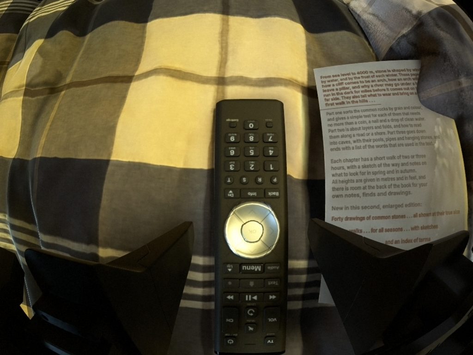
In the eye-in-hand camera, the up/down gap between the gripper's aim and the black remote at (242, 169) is 1.0 in up.
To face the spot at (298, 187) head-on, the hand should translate 1.6 in right and 0.3 in up.
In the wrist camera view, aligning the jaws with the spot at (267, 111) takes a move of 0.6 in right and 2.5 in up.
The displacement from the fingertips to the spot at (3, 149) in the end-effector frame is 10.4 in left, 2.1 in up and 1.5 in forward.
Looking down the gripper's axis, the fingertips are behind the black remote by 1.3 in.
